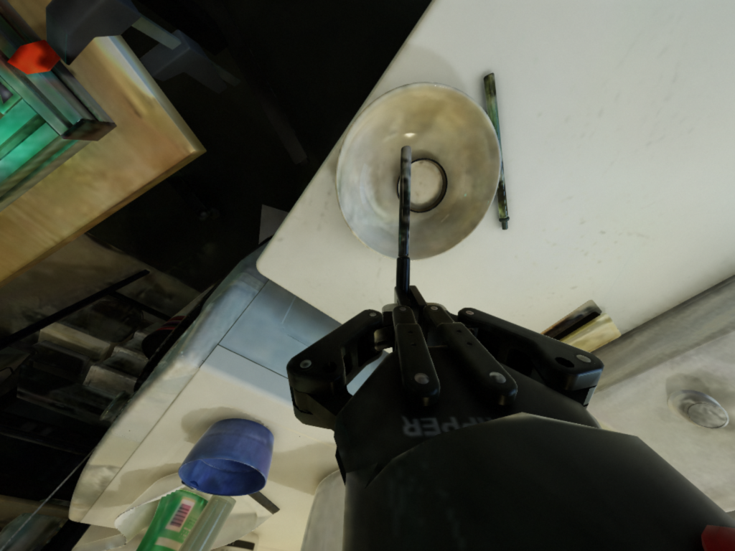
Operator: Find the depth of the black pen at (401, 283).
[A] 33 centimeters
[B] 66 centimeters
[C] 16 centimeters
Robot: [C]
Operator: Find the depth of the spot at pixel (24, 379).
[A] 151 centimeters
[B] 88 centimeters
Robot: [B]
Operator: Find the depth of the blue cup at (237, 464).
[A] 32 centimeters
[B] 49 centimeters
Robot: [A]
Operator: Find the depth of the spot at pixel (138, 339).
[A] 52 centimeters
[B] 108 centimeters
Robot: [B]
Operator: Find the depth of the spot at pixel (338, 199).
[A] 19 centimeters
[B] 2 centimeters
[C] 5 centimeters
[D] 9 centimeters
Robot: [A]
Operator: Find the depth of the spot at pixel (356, 156).
[A] 20 centimeters
[B] 28 centimeters
Robot: [A]
